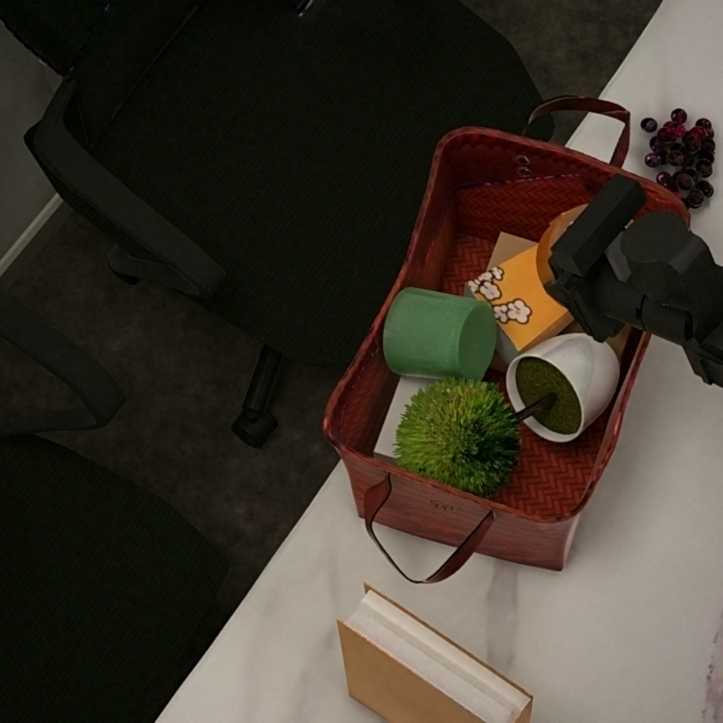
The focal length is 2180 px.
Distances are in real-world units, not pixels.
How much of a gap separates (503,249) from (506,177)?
0.079 meters

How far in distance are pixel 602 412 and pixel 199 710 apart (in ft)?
1.550

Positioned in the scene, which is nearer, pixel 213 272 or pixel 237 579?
pixel 213 272

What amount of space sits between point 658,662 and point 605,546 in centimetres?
12.3

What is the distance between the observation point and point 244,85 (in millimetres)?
2637

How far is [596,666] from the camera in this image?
2.055 meters

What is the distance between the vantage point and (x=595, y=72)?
3.112 metres

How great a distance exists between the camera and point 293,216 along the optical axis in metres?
2.566

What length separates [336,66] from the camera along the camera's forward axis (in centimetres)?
264.3

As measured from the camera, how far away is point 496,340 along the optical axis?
2.102 metres

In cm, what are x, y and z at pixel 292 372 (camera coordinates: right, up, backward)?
(-9.4, -1.5, -294.7)

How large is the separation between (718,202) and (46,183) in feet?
3.508

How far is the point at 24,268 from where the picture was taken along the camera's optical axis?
301.6cm

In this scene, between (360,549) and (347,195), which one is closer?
(360,549)

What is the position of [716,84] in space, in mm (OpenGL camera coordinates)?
(374, 292, -2294)

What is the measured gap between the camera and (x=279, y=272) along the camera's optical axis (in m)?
2.540

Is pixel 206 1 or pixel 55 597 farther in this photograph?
pixel 206 1
